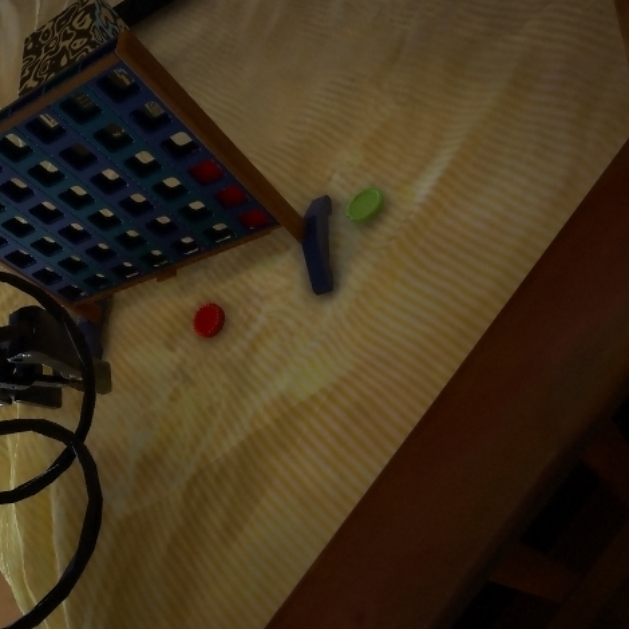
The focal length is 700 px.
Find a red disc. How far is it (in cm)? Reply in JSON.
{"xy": [208, 325], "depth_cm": 62.1}
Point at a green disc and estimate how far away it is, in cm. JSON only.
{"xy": [368, 200], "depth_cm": 56.4}
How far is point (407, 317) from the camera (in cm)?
49.0
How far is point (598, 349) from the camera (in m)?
0.328
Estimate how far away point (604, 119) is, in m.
0.465
